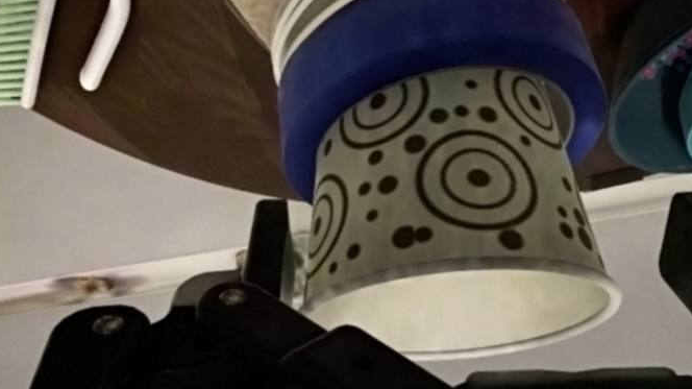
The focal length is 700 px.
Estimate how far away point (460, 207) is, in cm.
16.0
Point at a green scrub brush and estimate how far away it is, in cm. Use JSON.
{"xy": [28, 27], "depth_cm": 34.5}
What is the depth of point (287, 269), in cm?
13.3
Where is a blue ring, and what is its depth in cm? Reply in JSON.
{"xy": [480, 19], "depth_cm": 17.4}
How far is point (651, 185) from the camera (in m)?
1.051
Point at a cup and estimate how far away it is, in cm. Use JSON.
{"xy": [467, 194], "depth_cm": 16.2}
